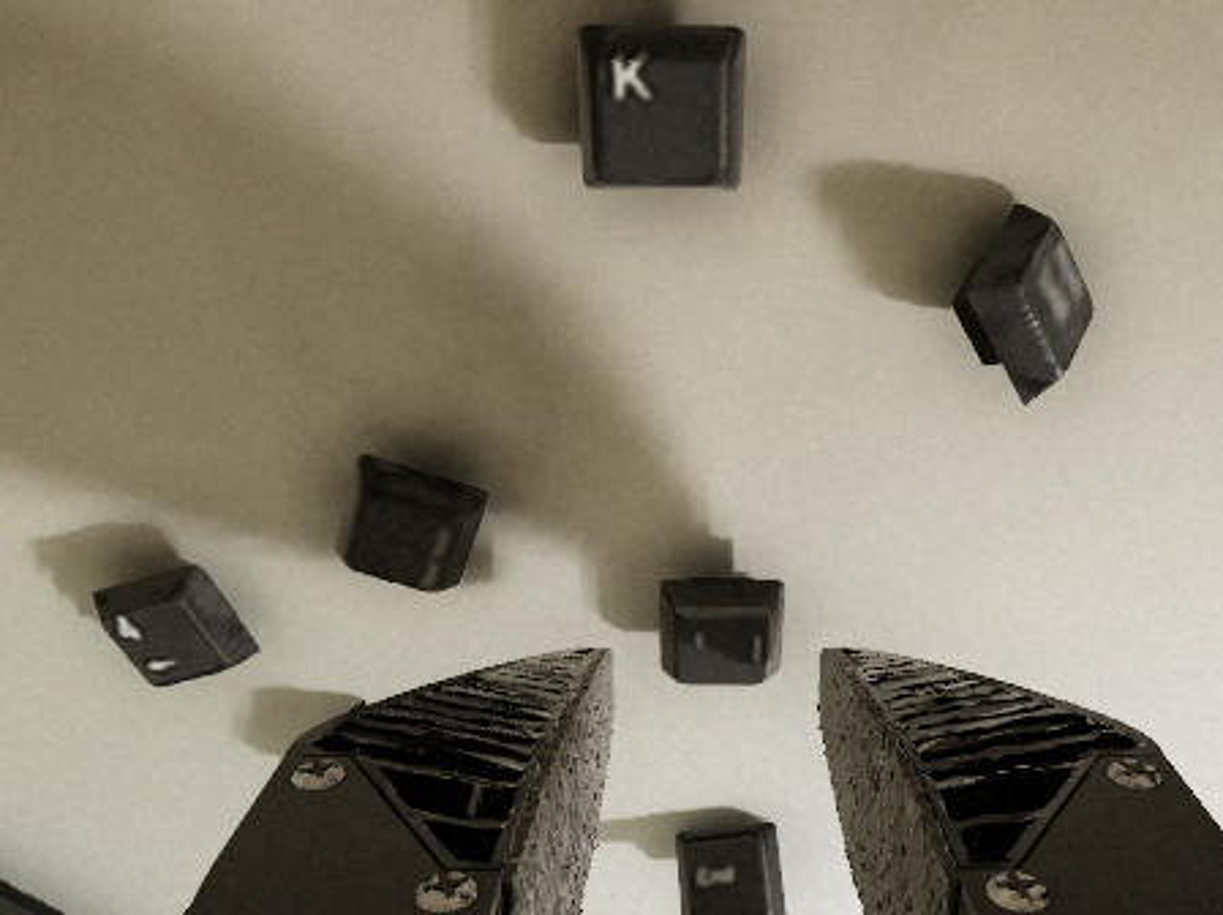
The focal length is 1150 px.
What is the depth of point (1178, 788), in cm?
10.5
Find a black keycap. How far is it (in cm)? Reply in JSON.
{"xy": [170, 641], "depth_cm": 16.3}
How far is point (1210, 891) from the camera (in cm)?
9.0
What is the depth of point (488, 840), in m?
0.099
